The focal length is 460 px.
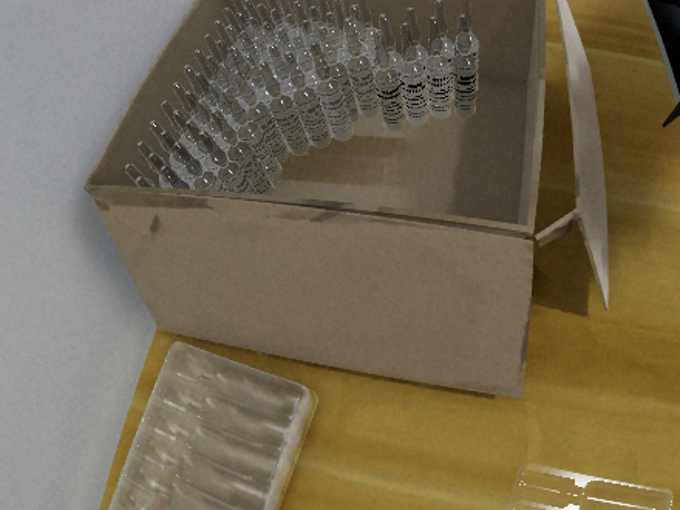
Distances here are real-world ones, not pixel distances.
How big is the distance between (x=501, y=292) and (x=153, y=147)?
25.3 cm

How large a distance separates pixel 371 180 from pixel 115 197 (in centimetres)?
18.1

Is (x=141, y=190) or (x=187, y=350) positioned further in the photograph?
(x=187, y=350)

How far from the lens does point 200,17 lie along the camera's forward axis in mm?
338

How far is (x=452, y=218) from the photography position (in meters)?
0.190

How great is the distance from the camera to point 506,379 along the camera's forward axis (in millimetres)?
221

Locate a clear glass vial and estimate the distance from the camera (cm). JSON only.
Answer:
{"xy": [416, 99], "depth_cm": 32.7}

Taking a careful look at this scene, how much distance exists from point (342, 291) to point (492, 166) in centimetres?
16.9

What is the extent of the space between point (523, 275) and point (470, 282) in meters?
0.024

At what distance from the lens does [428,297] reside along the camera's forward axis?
20.9cm

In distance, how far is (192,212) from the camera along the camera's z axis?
0.757ft

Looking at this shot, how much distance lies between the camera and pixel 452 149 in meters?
0.337

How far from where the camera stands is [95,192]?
25.0 cm

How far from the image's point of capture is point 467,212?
1.017 feet

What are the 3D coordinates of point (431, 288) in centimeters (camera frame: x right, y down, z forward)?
(4.2, 1.5, 20.5)

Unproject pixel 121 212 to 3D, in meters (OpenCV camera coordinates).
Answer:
(-0.129, -0.027, 0.251)

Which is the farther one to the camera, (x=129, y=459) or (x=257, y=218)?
(x=129, y=459)

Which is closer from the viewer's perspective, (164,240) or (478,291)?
(478,291)

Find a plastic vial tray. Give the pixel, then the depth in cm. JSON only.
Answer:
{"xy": [241, 441], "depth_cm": 24.7}
